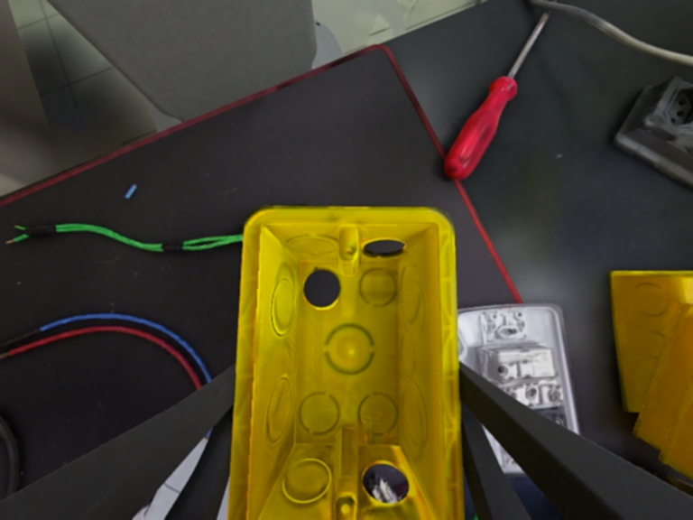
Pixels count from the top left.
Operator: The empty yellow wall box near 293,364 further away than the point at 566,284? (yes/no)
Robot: No
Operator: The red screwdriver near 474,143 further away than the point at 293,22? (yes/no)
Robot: No
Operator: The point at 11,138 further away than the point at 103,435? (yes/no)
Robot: Yes
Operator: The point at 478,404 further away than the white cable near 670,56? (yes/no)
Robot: No
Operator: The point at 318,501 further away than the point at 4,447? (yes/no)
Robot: No
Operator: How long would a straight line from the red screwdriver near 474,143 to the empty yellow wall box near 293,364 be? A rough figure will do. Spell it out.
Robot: Eight inches
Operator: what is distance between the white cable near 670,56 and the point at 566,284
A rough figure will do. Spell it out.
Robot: Seven inches
